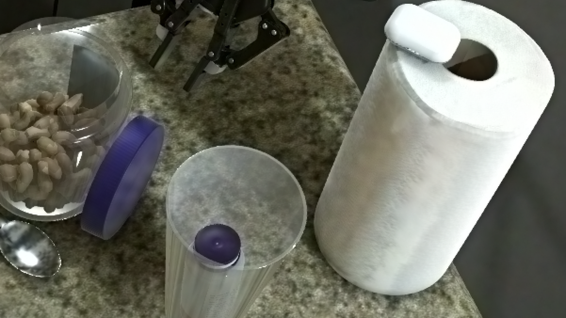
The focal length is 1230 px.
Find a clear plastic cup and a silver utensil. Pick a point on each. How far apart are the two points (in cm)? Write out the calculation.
Clear plastic cup: at (214, 312), depth ~ 101.1 cm
Silver utensil: at (32, 240), depth ~ 110.5 cm
Offset in the image plane ~ 17.9 cm
Depth offset = 110.5 - 101.1 = 9.4 cm
Distance = sqrt(offset in the image plane**2 + depth offset**2) = sqrt(17.9**2 + 9.4**2) = 20.2 cm
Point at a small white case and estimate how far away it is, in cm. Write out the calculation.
Location: (422, 39)
Opposite edges: (389, 17), (455, 50)
Size in the image = sqrt((455 - 389)**2 + (50 - 17)**2) = 74 px
True size ~ 5.9 cm
Distance = focal length * true size / size in the image = 1230 * 5.9 / 74 = 98.1 cm
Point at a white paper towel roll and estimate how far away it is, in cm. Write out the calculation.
Location: (396, 159)
Opposite edges: (357, 107), (496, 190)
Size in the image = sqrt((496 - 357)**2 + (190 - 107)**2) = 162 px
True size ~ 13.7 cm
Distance = focal length * true size / size in the image = 1230 * 13.7 / 162 = 104.0 cm
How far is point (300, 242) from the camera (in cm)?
117.5
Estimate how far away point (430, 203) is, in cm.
103.2
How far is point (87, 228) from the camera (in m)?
1.078
